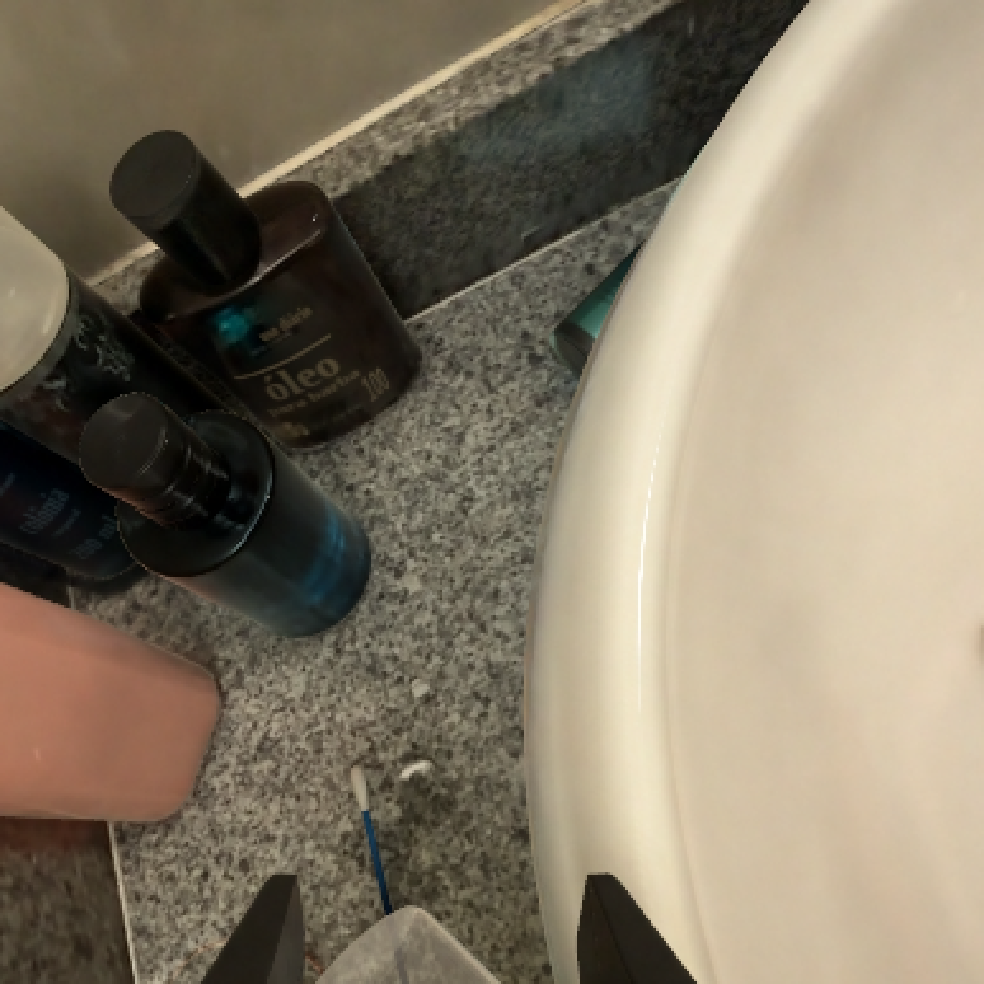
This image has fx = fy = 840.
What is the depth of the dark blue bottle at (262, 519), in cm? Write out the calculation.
Actual size ≈ 4.8 cm
Opposite edges: (201, 596), (302, 471)
Apparent size = √((302 − 201)² + (596 − 471)²) = 161 px
Distance = focal length × actual size / apparent size = 840 × 4.8 / 161 = 25.0 cm
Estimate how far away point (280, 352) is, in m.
0.265
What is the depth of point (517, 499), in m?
0.289
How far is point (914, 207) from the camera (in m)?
0.167
